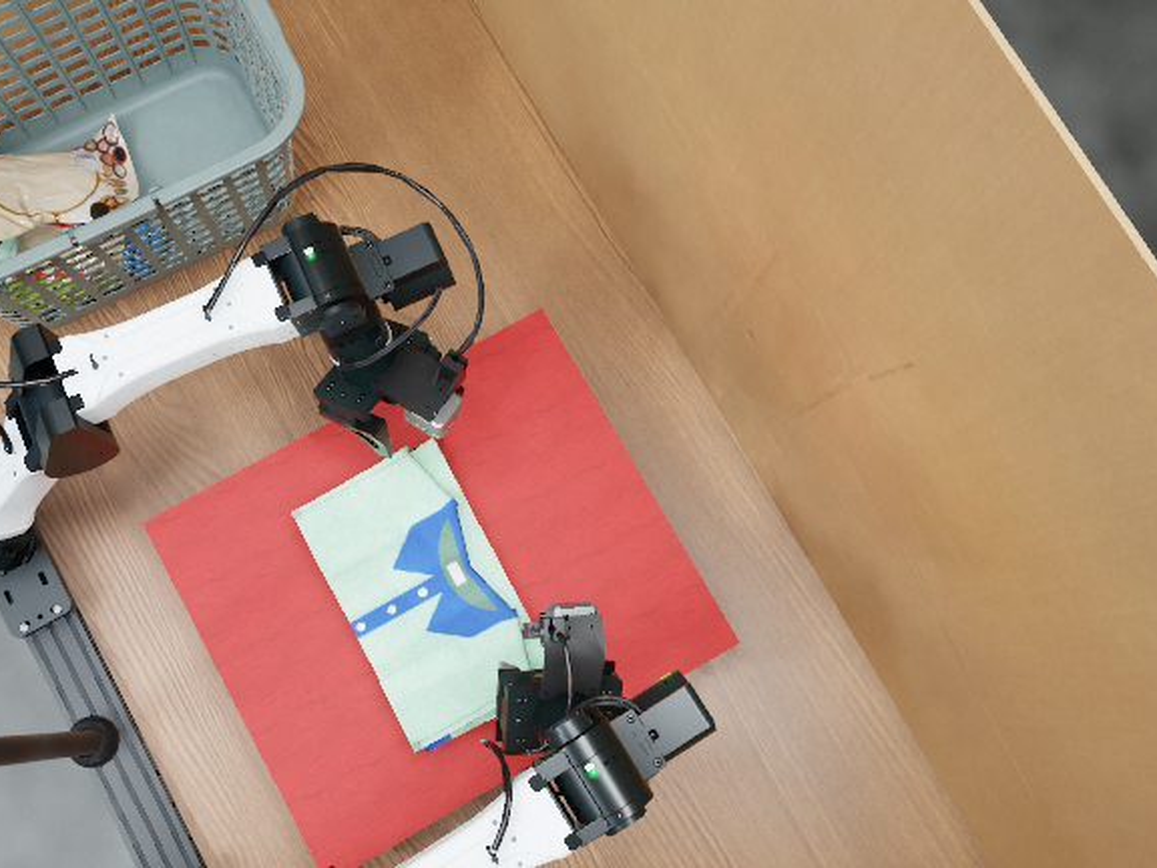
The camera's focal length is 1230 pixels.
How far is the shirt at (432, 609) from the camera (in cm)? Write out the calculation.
Physical size ≈ 28.3 cm
Endpoints: (361, 472), (489, 719)
Size in pixels = √((489 − 361)² + (719 − 472)²) = 278 px
Distance = focal length × physical size ÷ size in pixels = 1230 × 28.3 ÷ 278 = 125.2 cm
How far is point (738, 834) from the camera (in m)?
1.324
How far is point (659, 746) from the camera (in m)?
0.941
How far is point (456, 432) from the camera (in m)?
1.315
